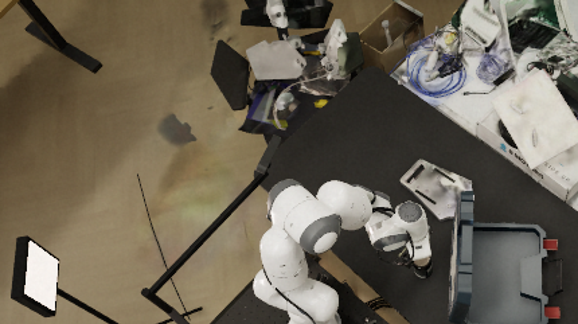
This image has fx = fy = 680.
Not the length, the width: how wide is the white flat panel at (543, 135)?
0.2m
Tell me the distance from the camera to the dark blue tool box at (479, 261).
2.4m
How long is the white flat panel at (543, 135) from one end to the other?
0.3m
What depth would a depth sensor at the camera report for the studio light?
2.3m
What distance is the white flat panel at (543, 135) from the camera at?
2.4m
